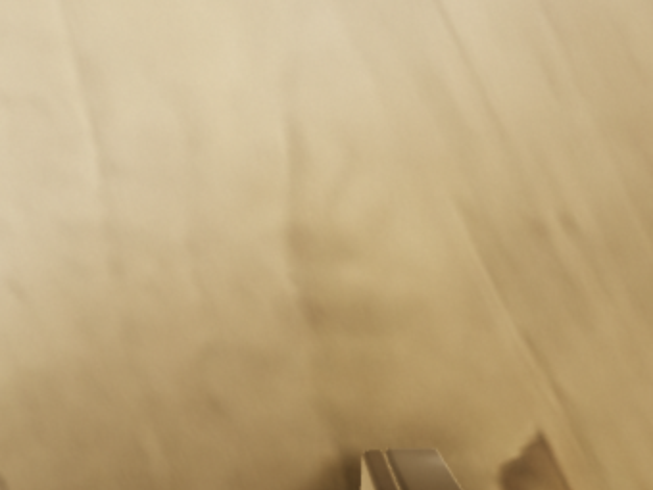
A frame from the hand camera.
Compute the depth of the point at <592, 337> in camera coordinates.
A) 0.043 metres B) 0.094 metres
B
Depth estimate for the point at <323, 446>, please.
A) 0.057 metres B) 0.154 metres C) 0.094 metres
C
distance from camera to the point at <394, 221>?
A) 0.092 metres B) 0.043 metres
A
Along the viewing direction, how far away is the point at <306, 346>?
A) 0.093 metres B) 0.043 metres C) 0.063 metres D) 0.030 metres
A
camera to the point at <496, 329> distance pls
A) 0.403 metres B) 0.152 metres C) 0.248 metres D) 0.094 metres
D
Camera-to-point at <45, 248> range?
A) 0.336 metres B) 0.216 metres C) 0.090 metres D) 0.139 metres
C
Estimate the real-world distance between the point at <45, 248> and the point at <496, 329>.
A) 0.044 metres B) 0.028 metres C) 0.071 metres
A
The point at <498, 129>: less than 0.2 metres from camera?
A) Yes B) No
A
